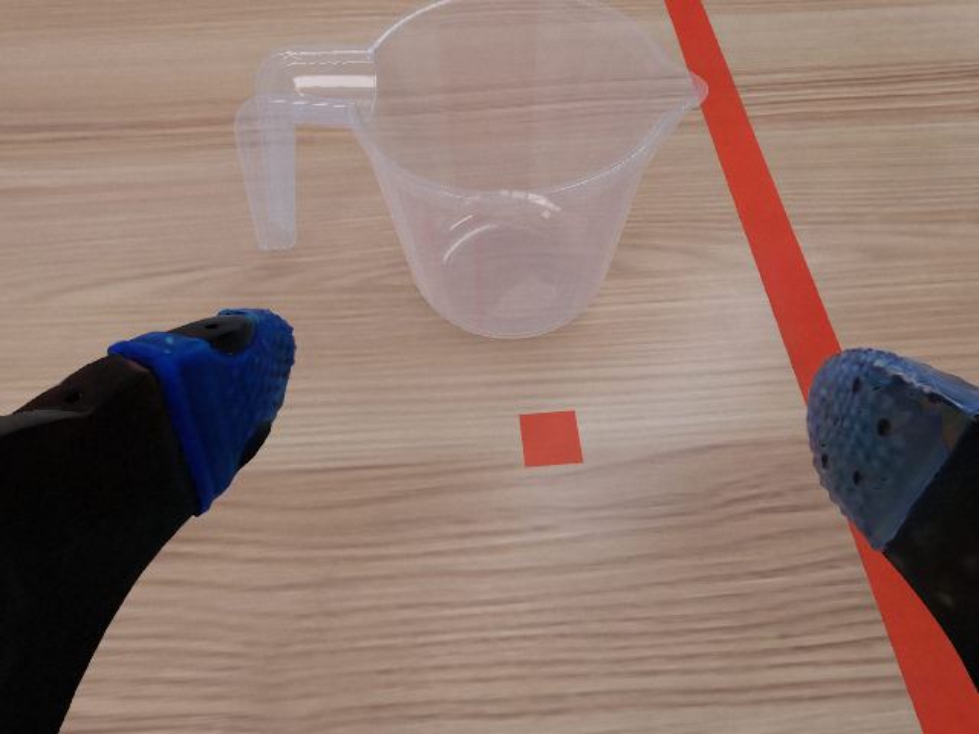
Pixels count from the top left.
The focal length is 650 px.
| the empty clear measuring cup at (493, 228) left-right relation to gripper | Left |
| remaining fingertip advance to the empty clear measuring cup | 0.058 metres |
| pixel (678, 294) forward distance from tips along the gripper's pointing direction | 0.121 metres |
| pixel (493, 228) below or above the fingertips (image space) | Above |
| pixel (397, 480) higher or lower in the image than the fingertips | Lower |
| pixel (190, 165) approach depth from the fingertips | 0.174 metres |
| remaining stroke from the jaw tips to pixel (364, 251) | 0.133 metres |
